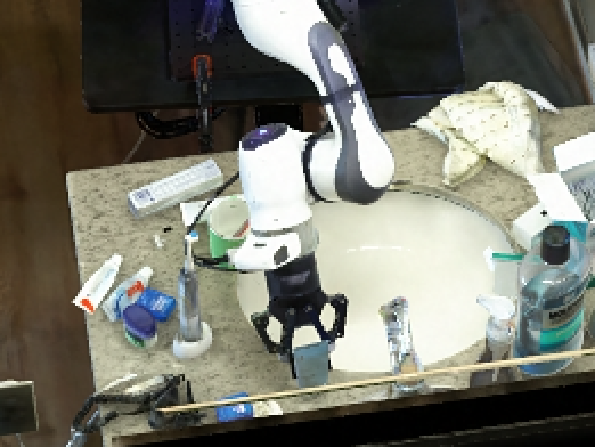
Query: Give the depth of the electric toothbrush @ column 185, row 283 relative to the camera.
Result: approx. 4.12 m
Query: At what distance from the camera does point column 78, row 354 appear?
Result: approx. 5.30 m
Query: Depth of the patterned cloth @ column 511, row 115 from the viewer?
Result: approx. 4.44 m
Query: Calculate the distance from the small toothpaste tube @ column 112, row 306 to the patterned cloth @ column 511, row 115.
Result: approx. 0.68 m
